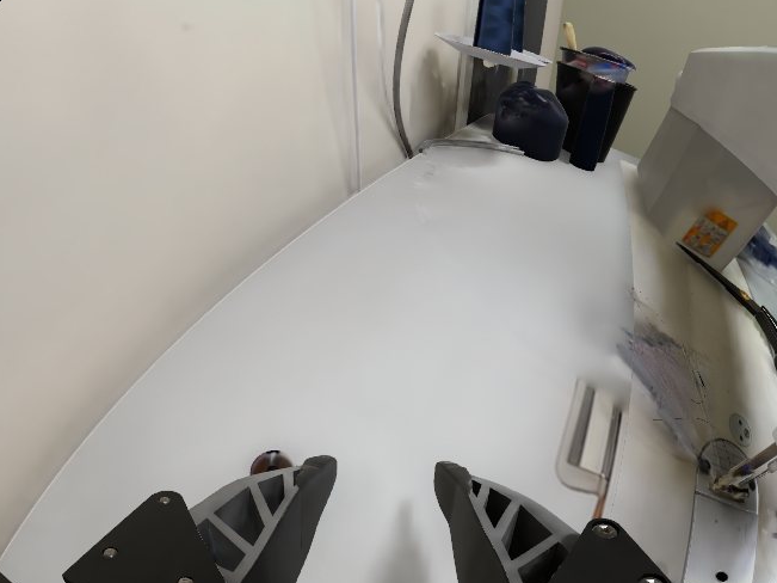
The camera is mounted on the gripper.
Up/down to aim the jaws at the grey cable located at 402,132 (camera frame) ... up
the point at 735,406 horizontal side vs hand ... right
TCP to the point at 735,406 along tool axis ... 5.5 cm
